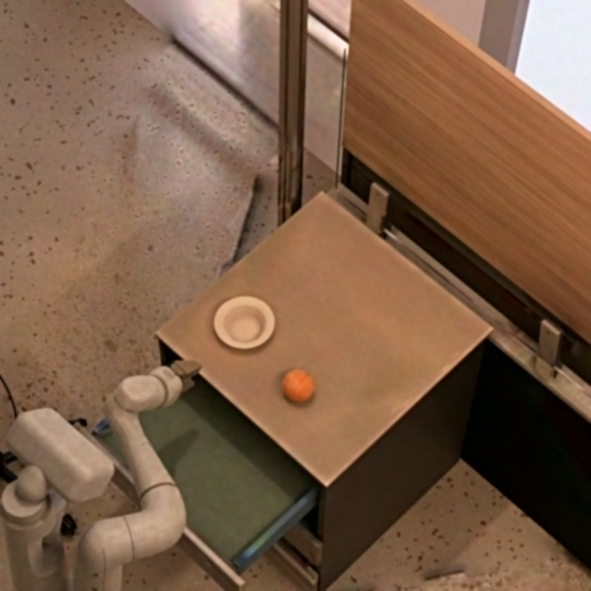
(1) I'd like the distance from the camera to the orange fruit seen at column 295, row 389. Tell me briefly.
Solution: 4.33 meters or so.
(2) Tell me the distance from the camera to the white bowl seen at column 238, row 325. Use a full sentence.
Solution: The white bowl seen at column 238, row 325 sits about 4.50 meters away.
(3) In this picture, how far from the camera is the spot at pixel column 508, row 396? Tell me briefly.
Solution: Depth: 4.72 meters.
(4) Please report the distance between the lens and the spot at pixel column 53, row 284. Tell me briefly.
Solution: The depth is 5.52 meters.
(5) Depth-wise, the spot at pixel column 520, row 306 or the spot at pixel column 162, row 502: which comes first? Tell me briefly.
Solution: That would be the spot at pixel column 162, row 502.
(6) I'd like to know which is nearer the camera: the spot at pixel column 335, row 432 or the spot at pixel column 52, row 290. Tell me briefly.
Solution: It's the spot at pixel column 335, row 432.
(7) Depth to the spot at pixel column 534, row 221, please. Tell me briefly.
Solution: About 4.23 meters.
